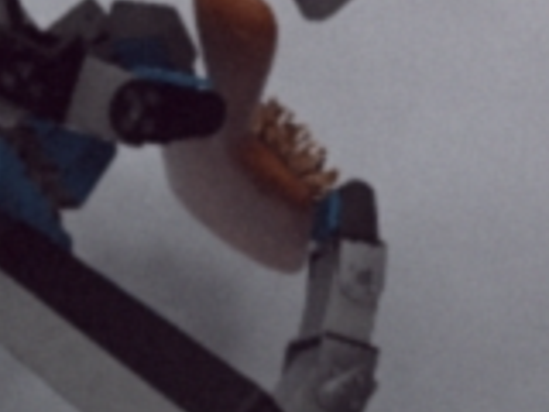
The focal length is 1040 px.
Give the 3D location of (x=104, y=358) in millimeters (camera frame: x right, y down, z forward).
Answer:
(-51, 47, 315)

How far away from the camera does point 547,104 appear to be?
25.87 inches

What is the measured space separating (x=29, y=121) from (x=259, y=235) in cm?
13.3

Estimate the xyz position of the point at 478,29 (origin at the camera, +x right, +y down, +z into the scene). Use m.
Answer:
(0.120, -0.108, 0.673)

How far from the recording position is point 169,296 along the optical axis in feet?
1.991

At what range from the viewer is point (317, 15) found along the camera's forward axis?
35.3 cm

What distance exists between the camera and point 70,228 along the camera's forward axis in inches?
24.33

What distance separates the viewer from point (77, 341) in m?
0.320

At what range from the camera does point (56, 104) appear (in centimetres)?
27.7

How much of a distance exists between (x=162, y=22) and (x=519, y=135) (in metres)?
0.319

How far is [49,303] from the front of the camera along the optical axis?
12.98 inches

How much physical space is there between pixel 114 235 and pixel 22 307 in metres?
0.287

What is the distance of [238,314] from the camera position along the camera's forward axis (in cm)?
60.6

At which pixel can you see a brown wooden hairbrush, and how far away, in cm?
(265, 214), 45.4 cm
